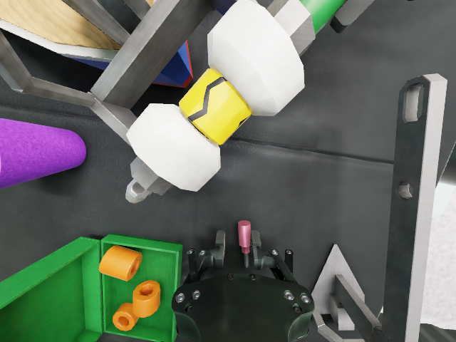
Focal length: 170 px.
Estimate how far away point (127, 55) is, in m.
0.08
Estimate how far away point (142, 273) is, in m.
0.23
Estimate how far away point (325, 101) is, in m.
0.18
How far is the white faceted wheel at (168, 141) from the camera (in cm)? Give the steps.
True size ~ 4.3 cm
Edge pixels: (141, 114), (208, 180)
Size in the image = sqrt((208 - 141)**2 + (180 - 114)**2) = 94 px
Distance = focal length * true size / size in the image = 170 * 4.3 / 94 = 7.8 cm
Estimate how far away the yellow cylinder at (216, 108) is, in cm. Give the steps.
True size ~ 2.9 cm
Edge pixels: (193, 85), (237, 129)
Size in the image = sqrt((237 - 193)**2 + (129 - 85)**2) = 62 px
Distance = focal length * true size / size in the image = 170 * 2.9 / 62 = 8.0 cm
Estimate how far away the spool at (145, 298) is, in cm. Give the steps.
True size ~ 3.0 cm
Edge pixels: (133, 298), (160, 298)
Size in the image = 160 - 133 = 27 px
Distance = focal length * true size / size in the image = 170 * 3.0 / 27 = 18.9 cm
